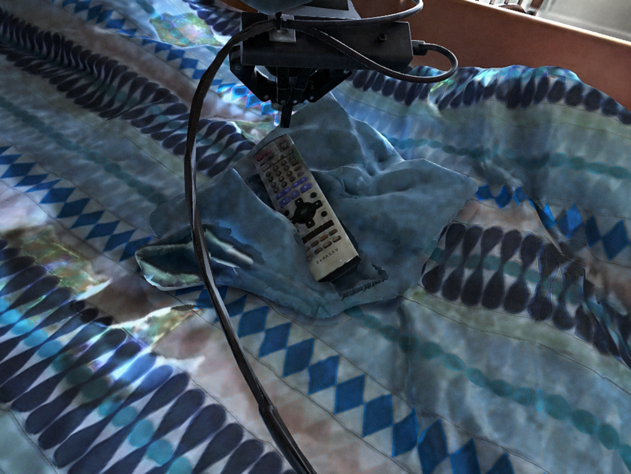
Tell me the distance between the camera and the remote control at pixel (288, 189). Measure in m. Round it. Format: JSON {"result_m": 0.49}
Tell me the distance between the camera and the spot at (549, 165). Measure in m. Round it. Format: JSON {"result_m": 0.50}
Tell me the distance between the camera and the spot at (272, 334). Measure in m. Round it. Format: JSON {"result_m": 0.40}
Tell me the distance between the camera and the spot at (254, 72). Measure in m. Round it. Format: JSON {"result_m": 0.49}
